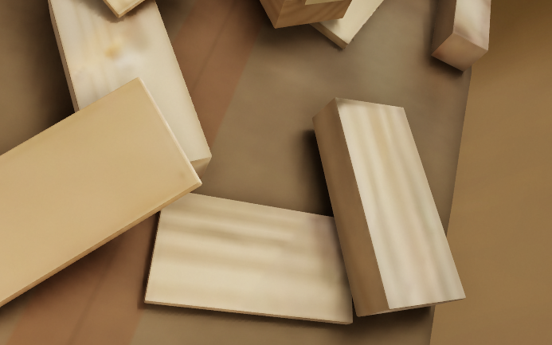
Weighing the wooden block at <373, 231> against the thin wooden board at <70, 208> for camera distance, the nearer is the thin wooden board.
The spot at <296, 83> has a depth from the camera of 243 mm.
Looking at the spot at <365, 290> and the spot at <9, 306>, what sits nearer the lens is the spot at <9, 306>.
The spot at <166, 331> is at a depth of 174 mm.
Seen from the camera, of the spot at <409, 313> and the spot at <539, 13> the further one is the spot at <539, 13>.
